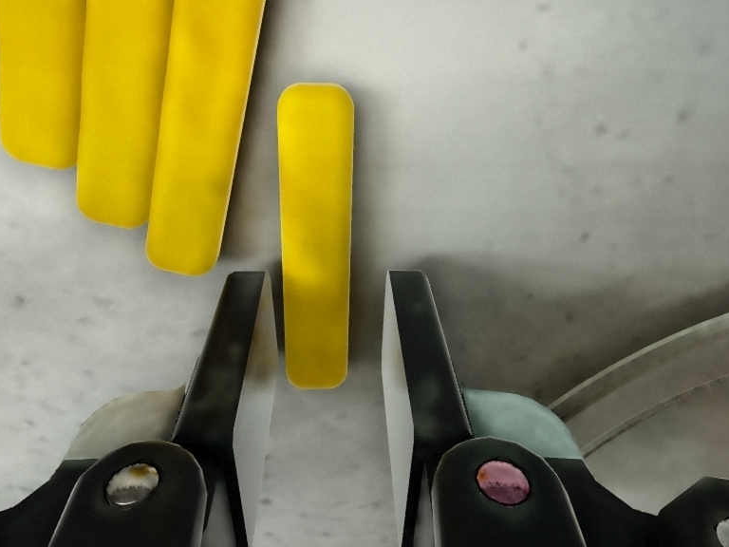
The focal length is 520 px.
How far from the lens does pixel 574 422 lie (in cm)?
9.2

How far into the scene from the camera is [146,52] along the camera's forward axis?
6.8 centimetres

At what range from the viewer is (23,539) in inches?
1.83

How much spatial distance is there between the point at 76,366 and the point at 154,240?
3.8 cm

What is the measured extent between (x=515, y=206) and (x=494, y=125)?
1.5cm

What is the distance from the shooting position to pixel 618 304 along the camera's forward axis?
4.10 inches

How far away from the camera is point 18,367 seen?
3.84 inches

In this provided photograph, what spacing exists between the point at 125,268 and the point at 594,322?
90mm

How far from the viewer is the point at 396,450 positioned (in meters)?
0.071

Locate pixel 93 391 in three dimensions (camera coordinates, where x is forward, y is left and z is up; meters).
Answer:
(0.102, 0.055, -0.024)

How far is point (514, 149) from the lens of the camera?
0.292 ft

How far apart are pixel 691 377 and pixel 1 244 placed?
12.2cm

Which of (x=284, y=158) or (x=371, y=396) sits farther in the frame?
(x=371, y=396)

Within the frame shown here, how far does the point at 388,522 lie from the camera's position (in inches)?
4.92

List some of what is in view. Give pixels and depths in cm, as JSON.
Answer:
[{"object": "yellow bar", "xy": [111, 130], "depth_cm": 7.2}]

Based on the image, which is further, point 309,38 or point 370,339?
point 370,339

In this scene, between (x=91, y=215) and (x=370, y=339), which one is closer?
(x=91, y=215)

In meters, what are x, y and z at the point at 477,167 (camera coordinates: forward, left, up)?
(0.090, -0.019, 0.018)
